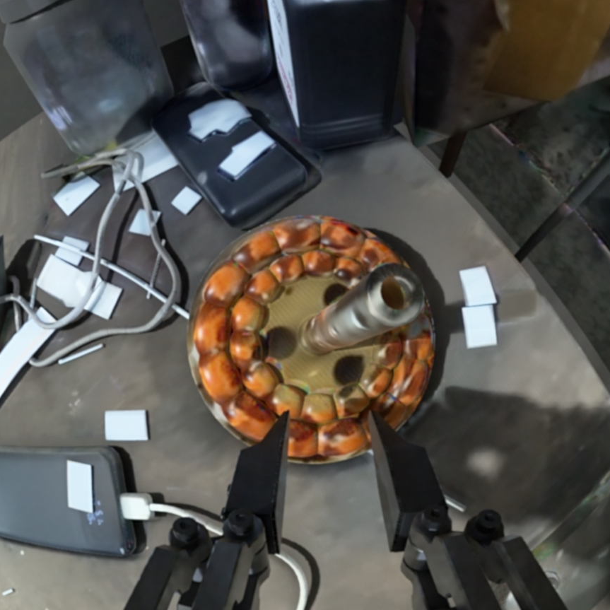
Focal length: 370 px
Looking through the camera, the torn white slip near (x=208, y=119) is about 0.258 meters away.
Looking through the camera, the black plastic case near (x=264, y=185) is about 0.234 meters away.
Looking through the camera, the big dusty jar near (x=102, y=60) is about 0.193 meters away.
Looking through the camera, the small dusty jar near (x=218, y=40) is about 0.238 meters away.
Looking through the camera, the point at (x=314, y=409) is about 0.170 meters away.
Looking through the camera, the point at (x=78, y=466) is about 0.182 meters away.
